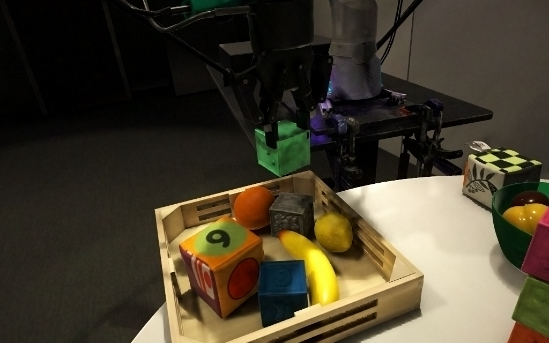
Query: Based on this photo, what's the distance between the mint green block at 293,152 and the yellow lemon at 326,225? (Unit: centimetres) Use a full sentence.
Result: The direct distance between the mint green block at 293,152 and the yellow lemon at 326,225 works out to 11.6 cm.
Query: From the camera's viewpoint, is the orange cube toy at 213,277 closer in than the yellow lemon at 326,225?
Result: Yep
Query: What's the as-the-crow-flies distance from pixel 437,5 to the orange cube toy at 213,277? (Unit: centimetres) Use a full sentence.
Result: The actual distance between pixel 437,5 and the orange cube toy at 213,277 is close to 200.4 cm.
Query: For this image, determine the depth of the mint green block at 293,152. (Unit: centimetres) Use a full sentence.
Result: The image puts the mint green block at 293,152 at a depth of 47.1 cm.
Query: Pixel 444,150 is how far from the camera? (Unit: centimetres) Tell me briefly.
Result: Pixel 444,150 appears at a camera distance of 80.1 cm.
Query: Estimate the camera's range to pixel 437,5. (Unit: centimetres) Tell me briefly.
Result: In camera coordinates, pixel 437,5 has a depth of 186.6 cm.
